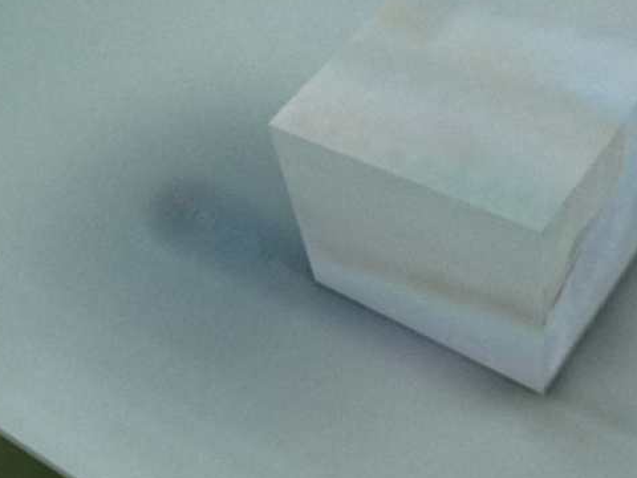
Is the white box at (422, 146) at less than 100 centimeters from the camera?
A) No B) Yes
B
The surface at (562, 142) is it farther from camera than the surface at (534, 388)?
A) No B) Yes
A
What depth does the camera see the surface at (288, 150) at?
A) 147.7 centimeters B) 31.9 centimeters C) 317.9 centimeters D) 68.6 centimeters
D
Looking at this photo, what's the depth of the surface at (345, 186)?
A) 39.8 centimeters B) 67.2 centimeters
B
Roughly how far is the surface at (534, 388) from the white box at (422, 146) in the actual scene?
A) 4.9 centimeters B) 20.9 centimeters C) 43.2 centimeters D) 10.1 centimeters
B
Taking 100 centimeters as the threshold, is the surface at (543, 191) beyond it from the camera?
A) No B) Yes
A
